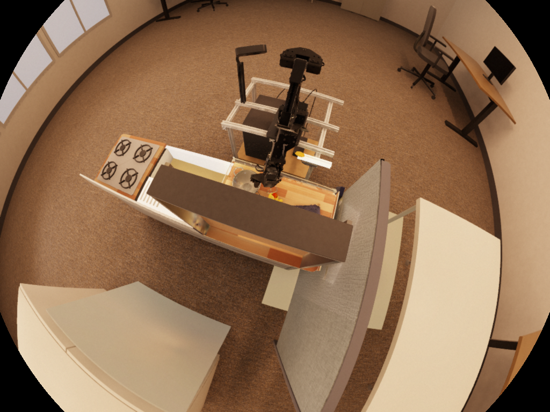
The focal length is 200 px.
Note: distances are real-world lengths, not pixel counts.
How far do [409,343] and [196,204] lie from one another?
0.59 metres

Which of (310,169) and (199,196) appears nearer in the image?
(199,196)

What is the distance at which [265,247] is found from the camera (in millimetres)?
639

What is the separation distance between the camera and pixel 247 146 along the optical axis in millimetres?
1057

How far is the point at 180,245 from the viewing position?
1.13 metres

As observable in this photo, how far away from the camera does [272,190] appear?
703 millimetres

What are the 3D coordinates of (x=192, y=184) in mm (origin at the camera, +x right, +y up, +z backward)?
(-135, 35, -310)

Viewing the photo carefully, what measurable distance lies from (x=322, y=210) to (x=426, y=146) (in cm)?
165.0

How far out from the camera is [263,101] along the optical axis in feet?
3.16

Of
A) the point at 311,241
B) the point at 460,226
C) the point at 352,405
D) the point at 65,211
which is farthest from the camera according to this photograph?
the point at 65,211

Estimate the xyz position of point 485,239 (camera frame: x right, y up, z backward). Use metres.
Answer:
(0.793, -0.126, -0.460)

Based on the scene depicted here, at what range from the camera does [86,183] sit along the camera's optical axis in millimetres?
1228

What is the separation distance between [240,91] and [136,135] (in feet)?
4.01

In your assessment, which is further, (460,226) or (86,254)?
(86,254)

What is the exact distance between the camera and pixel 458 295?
396 mm

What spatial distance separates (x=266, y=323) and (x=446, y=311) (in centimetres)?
90.6

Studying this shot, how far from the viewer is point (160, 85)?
63.57 inches

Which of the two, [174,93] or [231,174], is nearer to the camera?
[231,174]

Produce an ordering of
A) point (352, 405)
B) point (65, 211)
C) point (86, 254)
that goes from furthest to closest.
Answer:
point (65, 211) > point (86, 254) > point (352, 405)

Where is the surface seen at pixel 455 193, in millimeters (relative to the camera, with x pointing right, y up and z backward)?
(1691, 118, -1375)

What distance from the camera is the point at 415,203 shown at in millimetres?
1308

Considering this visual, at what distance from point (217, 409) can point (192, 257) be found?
103.9 cm

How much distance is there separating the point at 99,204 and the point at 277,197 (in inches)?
58.18
